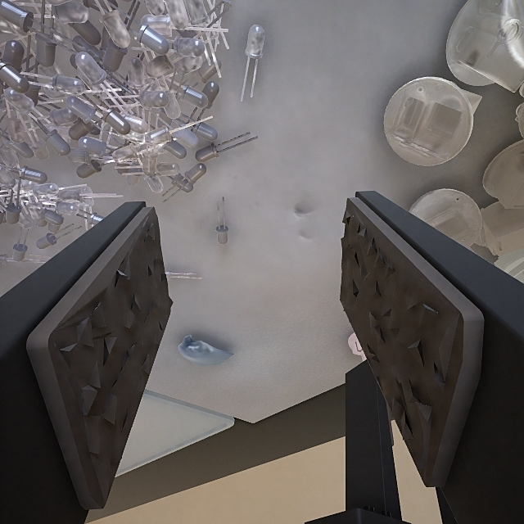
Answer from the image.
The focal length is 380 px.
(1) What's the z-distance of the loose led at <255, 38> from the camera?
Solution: 11.4 cm
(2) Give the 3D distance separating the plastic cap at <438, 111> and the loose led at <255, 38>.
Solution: 7.1 cm
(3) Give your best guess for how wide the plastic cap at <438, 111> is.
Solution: 2.9 cm
